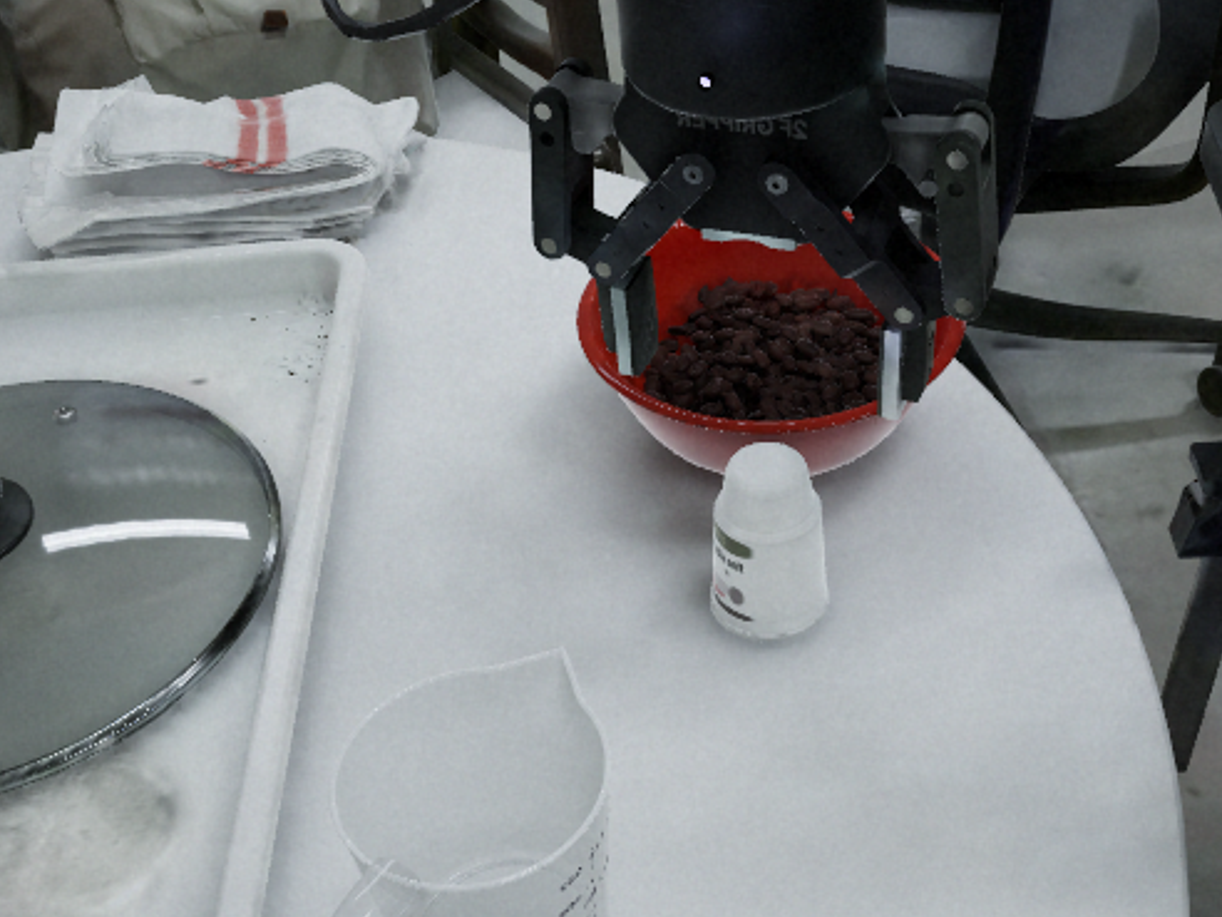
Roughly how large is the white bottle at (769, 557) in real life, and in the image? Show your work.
Physical size ≈ 7.7 cm
Edges: (769, 442), (769, 640)
Apparent size = 640 - 442 = 198 px
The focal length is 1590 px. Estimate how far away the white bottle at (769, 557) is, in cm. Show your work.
Depth = focal length * physical size / apparent size = 1590 * 7.7 / 198 = 61.8 cm
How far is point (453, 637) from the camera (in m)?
0.62
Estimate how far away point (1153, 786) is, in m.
0.55
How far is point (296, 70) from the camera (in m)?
1.17
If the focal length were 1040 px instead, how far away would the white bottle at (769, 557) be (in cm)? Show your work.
Depth = focal length * physical size / apparent size = 1040 * 7.7 / 198 = 40.4 cm
